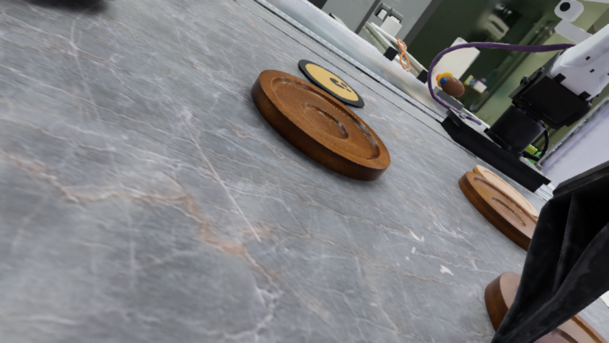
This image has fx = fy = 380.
The depth at the brown wooden coaster @ (x=283, y=102) is 25 centimeters.
The brown wooden coaster @ (x=283, y=102) and pixel (x=246, y=214) sit about 12 centimeters from each other.
Pixel (x=195, y=279) is at a depth of 11 centimeters.
The direct distance between pixel (x=245, y=205) and pixel (x=171, y=274) works out to 5 centimeters.
